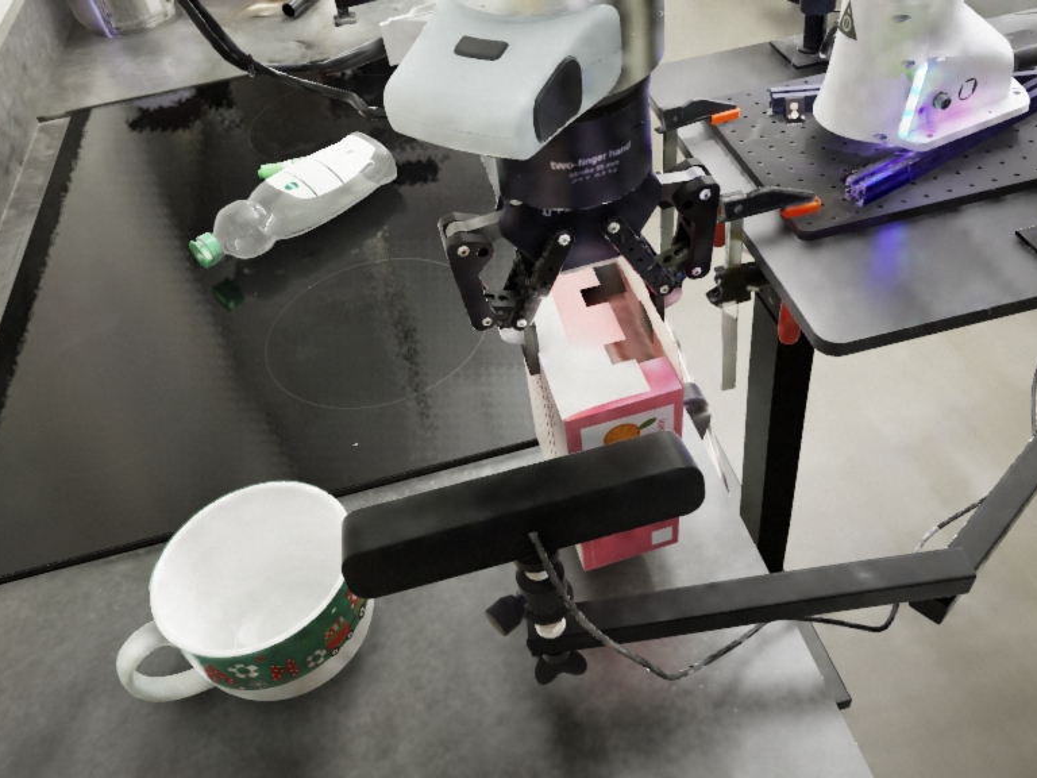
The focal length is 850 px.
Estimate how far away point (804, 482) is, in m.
1.739
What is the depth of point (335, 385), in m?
0.726
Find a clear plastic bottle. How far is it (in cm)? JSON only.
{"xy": [336, 188], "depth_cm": 87.8}
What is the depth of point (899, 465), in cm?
174.6
